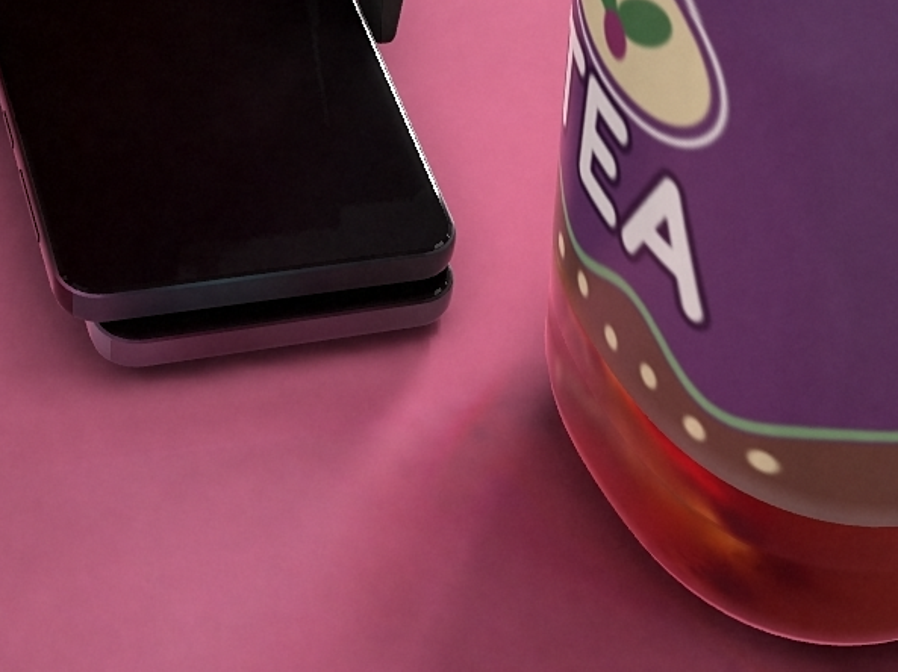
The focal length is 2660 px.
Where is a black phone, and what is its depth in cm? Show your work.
Pixel: (250, 84)
Edge pixels: (1, 107), (361, 10)
Size in pixels = sqrt((361 - 1)**2 + (107 - 10)**2) = 373 px
True size ~ 8.3 cm
Distance from the camera = focal length * true size / size in pixels = 2660 * 8.3 / 373 = 59.2 cm
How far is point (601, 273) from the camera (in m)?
0.463
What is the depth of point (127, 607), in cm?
47.4
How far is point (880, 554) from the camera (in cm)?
45.6
